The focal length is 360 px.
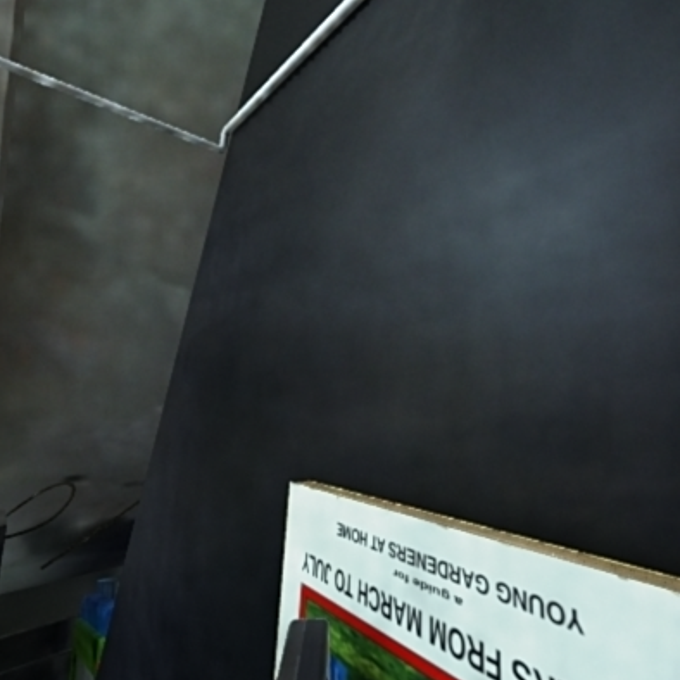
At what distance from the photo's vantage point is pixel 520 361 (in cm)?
9.5

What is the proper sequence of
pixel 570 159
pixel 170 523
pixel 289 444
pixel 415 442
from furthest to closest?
pixel 170 523, pixel 289 444, pixel 415 442, pixel 570 159

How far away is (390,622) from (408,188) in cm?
14.1

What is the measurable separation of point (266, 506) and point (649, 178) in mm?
182

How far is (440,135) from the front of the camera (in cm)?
12.8

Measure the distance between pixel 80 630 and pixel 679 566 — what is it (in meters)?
0.784

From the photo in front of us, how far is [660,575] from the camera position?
0.221 feet

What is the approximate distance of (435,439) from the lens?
0.360ft

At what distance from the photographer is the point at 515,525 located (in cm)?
8.9

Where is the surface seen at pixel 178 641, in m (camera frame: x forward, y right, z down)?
(0.220, -0.104, 0.196)

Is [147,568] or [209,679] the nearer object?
[209,679]

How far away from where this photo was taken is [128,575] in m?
0.314

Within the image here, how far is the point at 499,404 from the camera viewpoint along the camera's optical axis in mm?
97

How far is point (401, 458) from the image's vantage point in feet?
0.387

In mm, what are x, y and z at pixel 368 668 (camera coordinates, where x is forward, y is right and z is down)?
(100, 8, 97)

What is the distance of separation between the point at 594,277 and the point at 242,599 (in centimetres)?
20.4

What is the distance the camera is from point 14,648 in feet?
1.987

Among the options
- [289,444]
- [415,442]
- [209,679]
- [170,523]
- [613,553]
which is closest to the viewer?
[613,553]

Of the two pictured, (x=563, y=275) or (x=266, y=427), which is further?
(x=266, y=427)

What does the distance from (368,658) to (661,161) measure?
0.148 meters

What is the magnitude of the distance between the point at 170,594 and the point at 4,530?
388 mm

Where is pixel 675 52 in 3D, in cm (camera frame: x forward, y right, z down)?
(8.2, 7.4, -6.3)

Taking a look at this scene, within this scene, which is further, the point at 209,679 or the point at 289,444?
the point at 209,679
